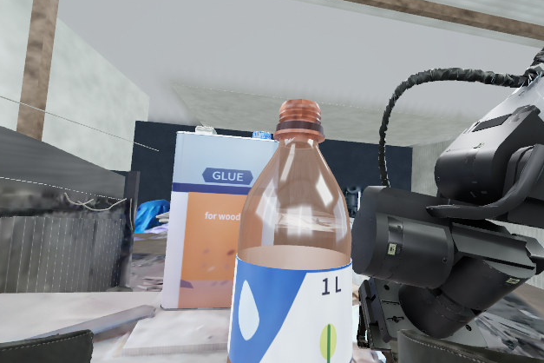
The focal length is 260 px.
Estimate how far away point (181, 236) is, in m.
0.416
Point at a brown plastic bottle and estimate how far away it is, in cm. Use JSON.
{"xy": [273, 302], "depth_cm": 11.9}
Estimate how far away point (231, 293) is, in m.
0.425
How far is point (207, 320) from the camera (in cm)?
39.1
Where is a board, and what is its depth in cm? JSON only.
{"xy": [208, 338], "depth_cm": 35.7}
